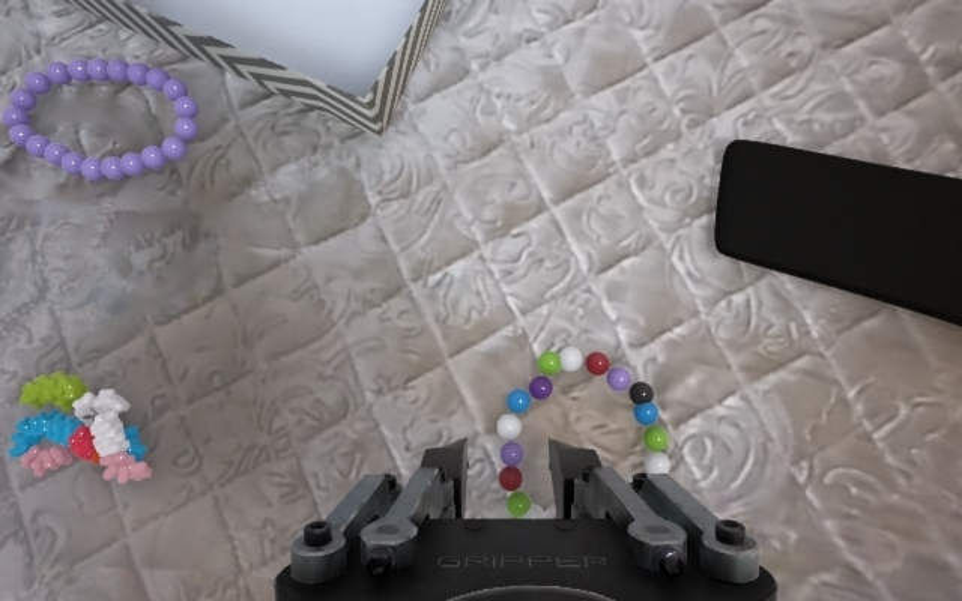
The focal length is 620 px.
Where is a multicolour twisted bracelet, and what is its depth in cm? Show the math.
Position in the image: (114, 448)
Edges: (19, 422), (137, 431)
Apparent span = sqrt((137 - 19)^2 + (431 - 422)^2) = 118 px
True span: about 4.6 cm
Distance from the camera = focal length * true span / apparent span = 620 * 4.6 / 118 = 24.2 cm
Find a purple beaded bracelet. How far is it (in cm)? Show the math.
Position in the image: (42, 86)
Edges: (99, 58), (99, 179)
Apparent span = 179 - 58 = 121 px
True span: about 5.4 cm
Distance from the camera = focal length * true span / apparent span = 620 * 5.4 / 121 = 27.7 cm
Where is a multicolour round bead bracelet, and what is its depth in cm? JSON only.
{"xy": [520, 508], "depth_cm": 23.2}
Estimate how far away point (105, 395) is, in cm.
24.3
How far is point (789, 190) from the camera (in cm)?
24.6
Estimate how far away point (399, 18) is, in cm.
27.3
